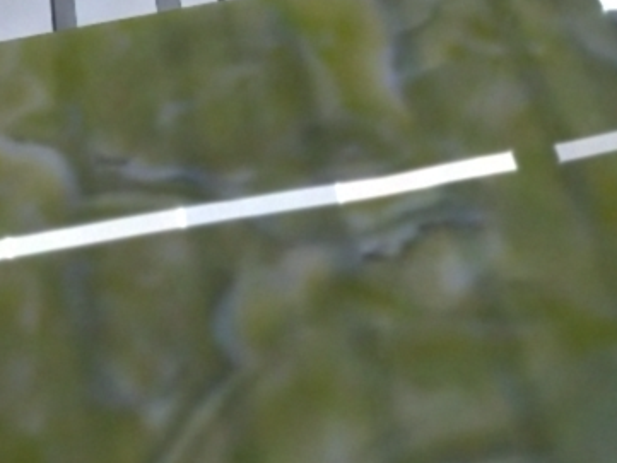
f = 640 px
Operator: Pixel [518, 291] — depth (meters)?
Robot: 0.196 meters
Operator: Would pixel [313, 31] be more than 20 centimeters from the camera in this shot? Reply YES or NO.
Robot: YES
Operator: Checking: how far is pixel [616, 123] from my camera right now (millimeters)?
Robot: 225 millimeters
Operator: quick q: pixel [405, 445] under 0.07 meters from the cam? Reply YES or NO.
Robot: NO
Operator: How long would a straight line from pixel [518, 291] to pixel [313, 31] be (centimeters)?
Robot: 12.1 centimeters
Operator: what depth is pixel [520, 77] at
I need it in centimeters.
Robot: 23.5 centimeters
